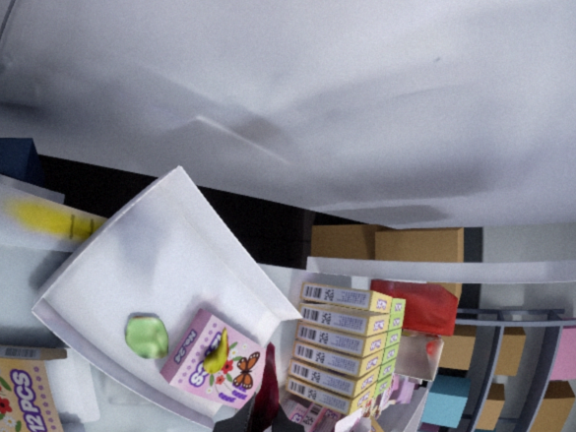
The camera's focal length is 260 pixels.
Q1. Is pixel x=357, y=382 or the dark red scrap at x=263, y=397 the nearer one?
A1. The dark red scrap at x=263, y=397

Q2. Is the yellow-green teardrop trinket at x=210, y=364 in excess of 7 cm from the lens?
A2. Yes

Q3. Looking at this photo, would you say pixel x=302, y=375 is nearer to the camera than the small pink box at x=215, y=388?
A3. No

